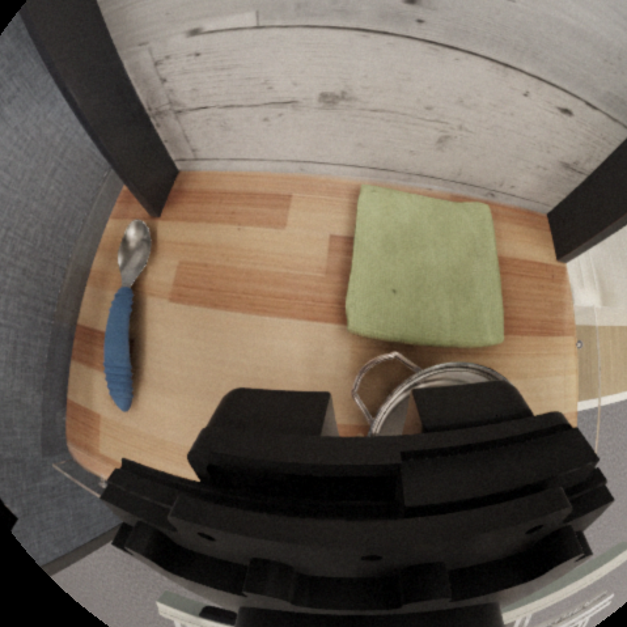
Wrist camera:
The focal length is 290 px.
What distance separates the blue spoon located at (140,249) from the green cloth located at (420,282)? 203 mm
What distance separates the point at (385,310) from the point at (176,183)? 193 mm
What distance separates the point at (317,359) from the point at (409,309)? 63 mm
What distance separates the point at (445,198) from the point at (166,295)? 218 mm
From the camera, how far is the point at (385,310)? 171 mm
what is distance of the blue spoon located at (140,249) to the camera 196 mm
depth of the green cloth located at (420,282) 175 mm
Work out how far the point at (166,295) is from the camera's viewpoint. 189 mm
